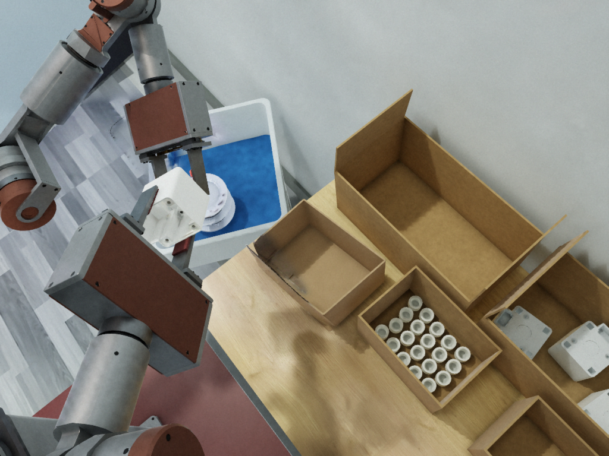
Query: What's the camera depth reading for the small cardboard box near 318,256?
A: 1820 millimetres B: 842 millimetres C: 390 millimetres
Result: B
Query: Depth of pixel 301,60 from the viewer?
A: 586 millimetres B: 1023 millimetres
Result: B
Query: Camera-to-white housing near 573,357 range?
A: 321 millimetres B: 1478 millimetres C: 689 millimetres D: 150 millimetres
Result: C
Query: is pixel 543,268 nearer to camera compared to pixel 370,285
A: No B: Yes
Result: B
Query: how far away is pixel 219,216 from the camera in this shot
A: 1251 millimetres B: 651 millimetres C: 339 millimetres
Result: A
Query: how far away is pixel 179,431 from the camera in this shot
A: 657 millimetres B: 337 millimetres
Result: B
